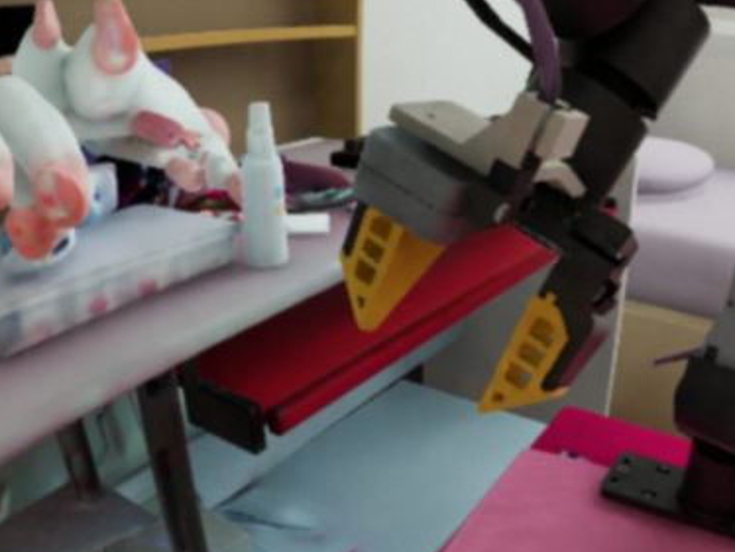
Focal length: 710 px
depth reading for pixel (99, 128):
54 cm
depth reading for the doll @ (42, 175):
32 cm
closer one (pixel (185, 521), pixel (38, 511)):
pixel (185, 521)
